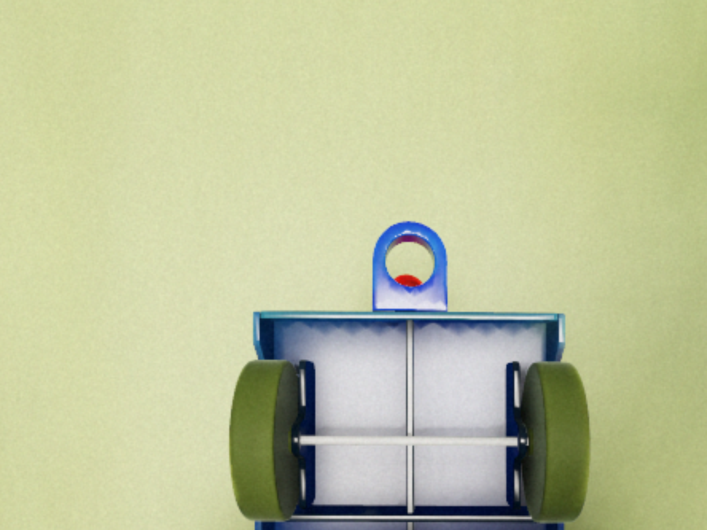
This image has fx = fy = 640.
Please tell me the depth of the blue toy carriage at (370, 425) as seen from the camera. roughly 0.16 m
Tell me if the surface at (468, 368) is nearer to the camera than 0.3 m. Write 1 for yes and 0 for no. 1
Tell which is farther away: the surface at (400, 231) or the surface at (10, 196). the surface at (10, 196)
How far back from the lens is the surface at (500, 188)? roughly 0.25 m
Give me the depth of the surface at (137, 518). roughly 0.24 m
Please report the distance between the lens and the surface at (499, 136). roughly 0.26 m
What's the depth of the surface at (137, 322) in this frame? roughly 0.25 m
